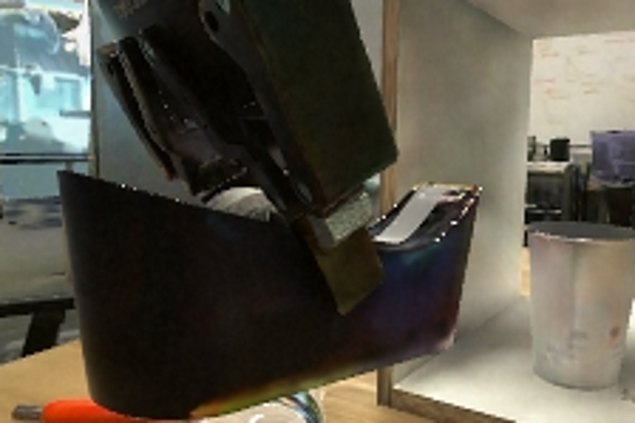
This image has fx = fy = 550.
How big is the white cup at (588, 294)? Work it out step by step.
Physical size ≈ 13.1 cm
Edges: (588, 221), (588, 391)
Size in pixels = 391 - 221 = 170 px
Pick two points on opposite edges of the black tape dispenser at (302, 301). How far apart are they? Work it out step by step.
Physical size ≈ 14.3 cm
Edges: (73, 293), (459, 308)
Size in pixels = √((459 - 73)² + (308 - 293)²) = 386 px
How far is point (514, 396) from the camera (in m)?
0.372
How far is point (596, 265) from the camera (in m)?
0.359
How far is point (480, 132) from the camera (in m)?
0.486
